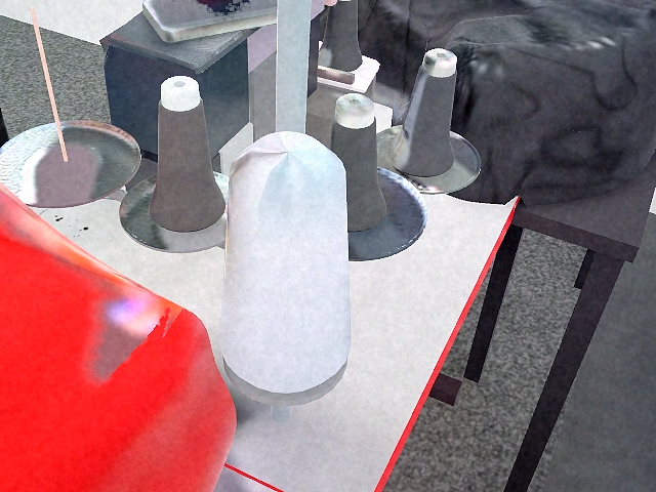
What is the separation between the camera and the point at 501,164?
948mm

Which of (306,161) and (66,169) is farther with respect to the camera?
(66,169)

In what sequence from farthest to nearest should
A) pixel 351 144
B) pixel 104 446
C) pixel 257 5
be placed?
pixel 257 5 > pixel 351 144 > pixel 104 446

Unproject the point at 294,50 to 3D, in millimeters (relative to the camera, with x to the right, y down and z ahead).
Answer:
(-21, -121, 467)

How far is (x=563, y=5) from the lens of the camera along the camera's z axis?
0.991 meters

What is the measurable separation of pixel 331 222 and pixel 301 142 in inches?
1.92

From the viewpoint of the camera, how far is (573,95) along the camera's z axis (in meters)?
0.920

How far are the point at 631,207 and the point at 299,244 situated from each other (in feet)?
2.336

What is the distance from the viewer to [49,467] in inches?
14.79

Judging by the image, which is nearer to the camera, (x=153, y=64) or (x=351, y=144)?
(x=351, y=144)

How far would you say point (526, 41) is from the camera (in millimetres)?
940

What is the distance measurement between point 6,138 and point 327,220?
44.50 inches

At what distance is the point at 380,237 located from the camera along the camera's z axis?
639 mm

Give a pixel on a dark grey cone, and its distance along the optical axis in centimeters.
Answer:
(182,119), 55.2 centimeters

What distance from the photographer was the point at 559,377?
1.146 meters

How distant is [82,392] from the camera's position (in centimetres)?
39.9

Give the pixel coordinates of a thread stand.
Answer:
[80, 157]

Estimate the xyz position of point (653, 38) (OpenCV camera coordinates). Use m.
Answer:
(0.420, -0.268, 0.970)

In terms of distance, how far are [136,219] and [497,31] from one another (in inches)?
22.62

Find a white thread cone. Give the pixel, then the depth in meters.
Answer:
(288,329), 0.460 meters
